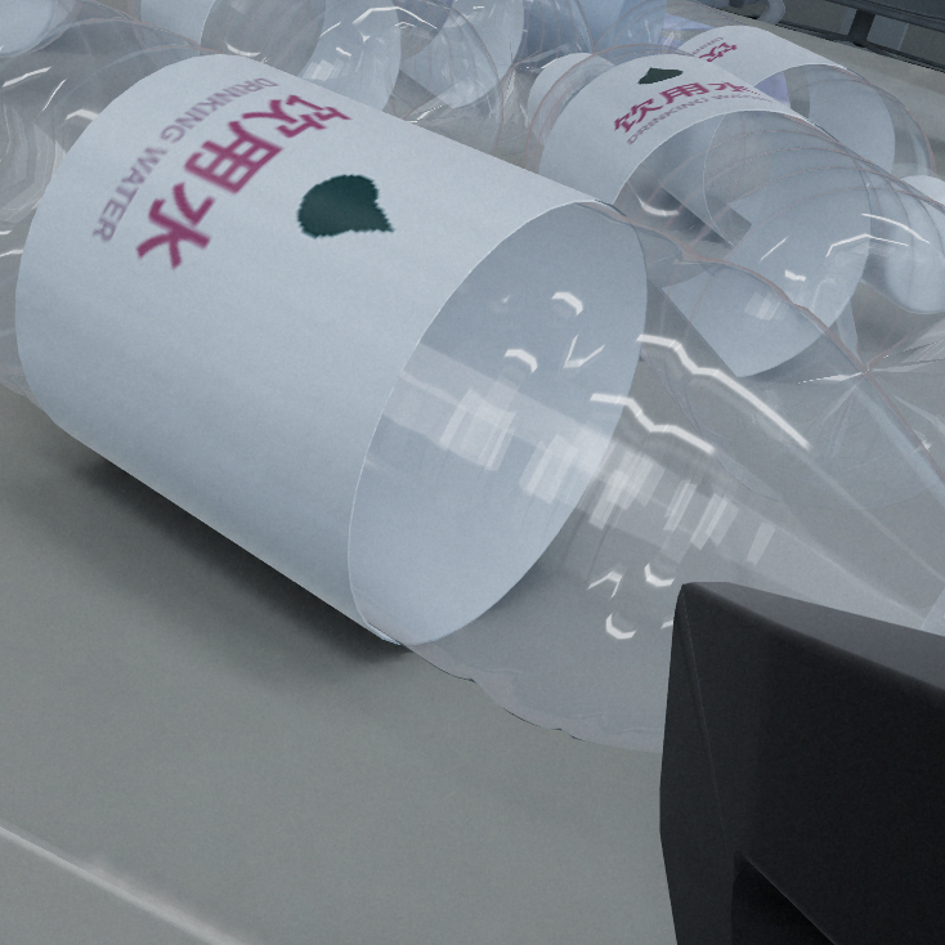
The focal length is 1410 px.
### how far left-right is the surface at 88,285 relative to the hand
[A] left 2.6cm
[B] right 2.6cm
[A]

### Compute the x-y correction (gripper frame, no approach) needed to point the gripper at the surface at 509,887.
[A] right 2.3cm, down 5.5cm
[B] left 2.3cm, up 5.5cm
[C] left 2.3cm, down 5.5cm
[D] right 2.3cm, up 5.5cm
[A]

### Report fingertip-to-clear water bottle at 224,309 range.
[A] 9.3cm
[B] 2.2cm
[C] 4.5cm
[A]

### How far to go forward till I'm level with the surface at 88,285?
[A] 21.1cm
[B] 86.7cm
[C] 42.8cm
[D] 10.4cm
[D]

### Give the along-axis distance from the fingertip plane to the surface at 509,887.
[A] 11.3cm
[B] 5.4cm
[B]

